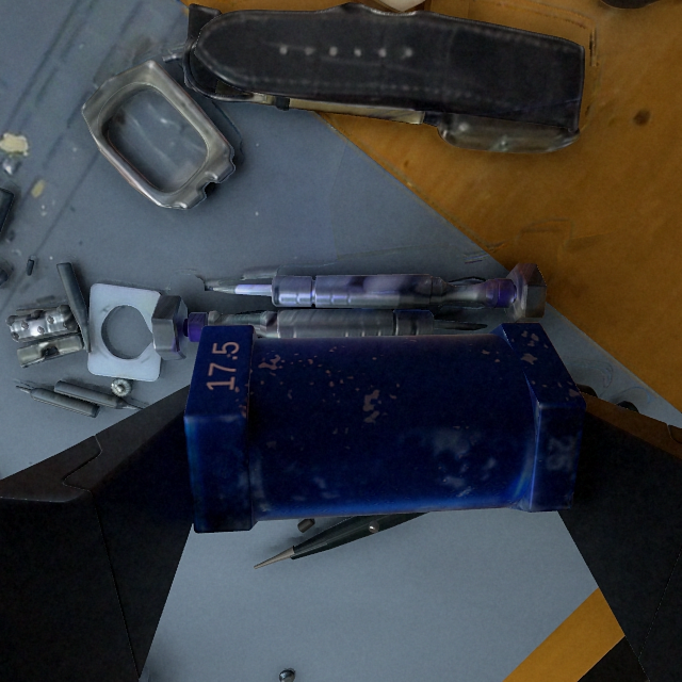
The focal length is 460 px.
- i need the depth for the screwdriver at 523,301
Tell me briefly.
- I'd estimate 143 mm.
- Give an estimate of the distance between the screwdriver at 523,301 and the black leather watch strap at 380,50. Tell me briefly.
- roughly 84 mm
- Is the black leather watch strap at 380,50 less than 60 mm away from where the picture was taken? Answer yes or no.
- no
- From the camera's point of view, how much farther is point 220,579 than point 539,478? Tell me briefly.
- Around 98 mm, I think.
